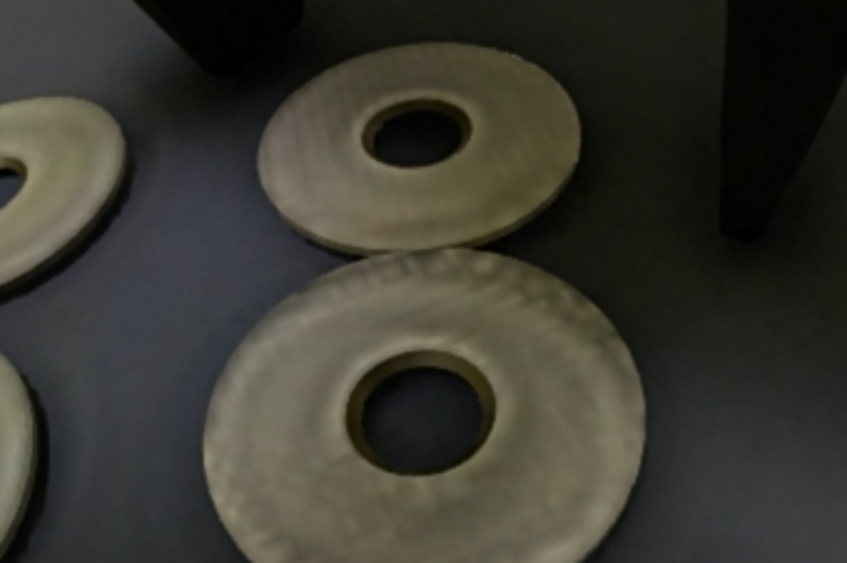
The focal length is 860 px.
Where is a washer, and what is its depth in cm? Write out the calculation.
Location: (332, 128)
Endpoints: (259, 160), (580, 134)
Apparent span = sqrt((580 - 259)**2 + (160 - 134)**2) = 322 px
Physical span ~ 3.0 cm
Distance = focal length * physical span / apparent span = 860 * 3.0 / 322 = 8.0 cm
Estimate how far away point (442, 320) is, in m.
0.063
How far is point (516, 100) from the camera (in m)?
0.080
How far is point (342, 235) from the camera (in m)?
0.071
